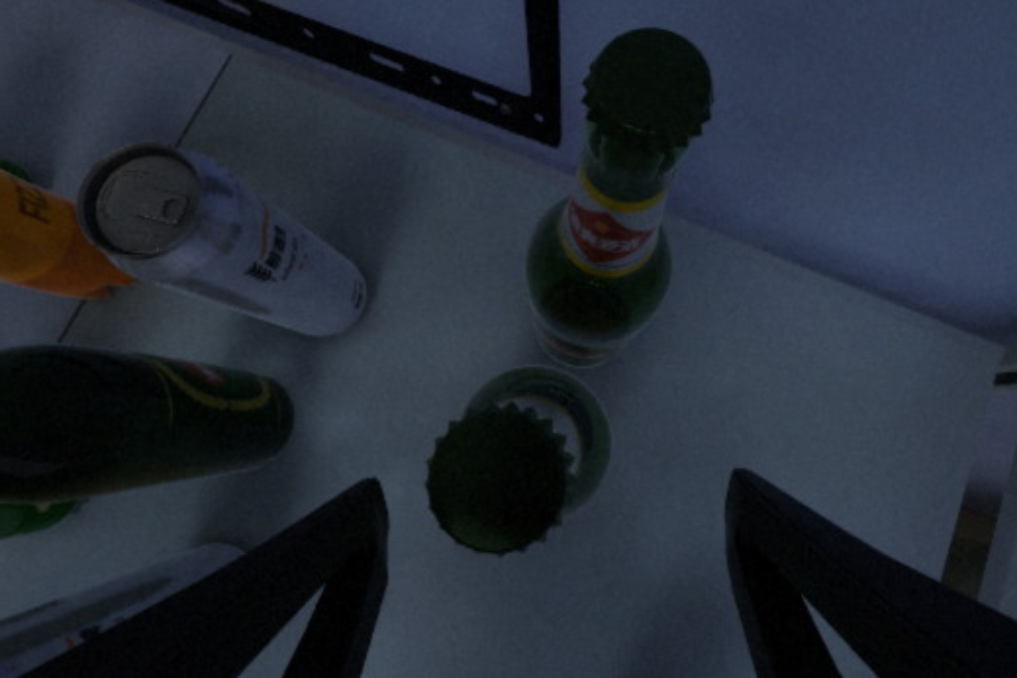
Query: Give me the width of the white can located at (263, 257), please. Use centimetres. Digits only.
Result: 6.3
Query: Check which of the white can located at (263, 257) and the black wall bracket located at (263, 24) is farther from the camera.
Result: black wall bracket
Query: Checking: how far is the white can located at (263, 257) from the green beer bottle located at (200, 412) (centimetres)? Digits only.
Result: 9.7
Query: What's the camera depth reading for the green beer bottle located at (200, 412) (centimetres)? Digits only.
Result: 24.8
